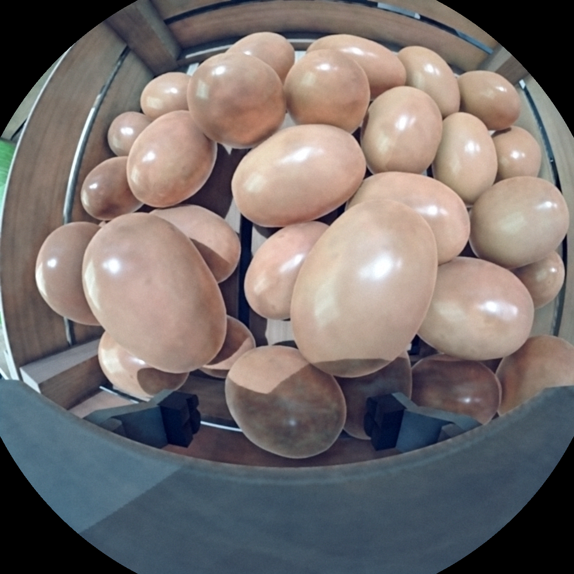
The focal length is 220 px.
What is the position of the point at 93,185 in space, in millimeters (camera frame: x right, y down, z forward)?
(-129, -68, 98)

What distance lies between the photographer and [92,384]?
0.359 ft

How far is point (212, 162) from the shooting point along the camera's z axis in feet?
0.419

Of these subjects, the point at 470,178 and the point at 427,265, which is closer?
the point at 427,265

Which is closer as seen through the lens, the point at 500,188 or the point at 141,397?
the point at 500,188

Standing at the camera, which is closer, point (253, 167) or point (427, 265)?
point (427, 265)

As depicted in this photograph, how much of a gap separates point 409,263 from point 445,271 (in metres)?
0.059

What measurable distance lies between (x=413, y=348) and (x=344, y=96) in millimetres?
204

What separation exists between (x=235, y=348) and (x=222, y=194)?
0.116 meters

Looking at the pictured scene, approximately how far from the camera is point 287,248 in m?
0.117

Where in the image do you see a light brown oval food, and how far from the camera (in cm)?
(161, 152), 9.2 cm

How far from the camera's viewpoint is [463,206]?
0.085 m

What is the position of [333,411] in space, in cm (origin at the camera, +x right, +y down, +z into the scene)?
(1.8, 4.9, 7.7)

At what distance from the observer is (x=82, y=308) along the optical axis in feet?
0.270

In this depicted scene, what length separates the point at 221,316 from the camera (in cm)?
9.9

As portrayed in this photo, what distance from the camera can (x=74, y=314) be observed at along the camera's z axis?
8.1cm

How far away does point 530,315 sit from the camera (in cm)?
6.4

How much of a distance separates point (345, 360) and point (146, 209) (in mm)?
199
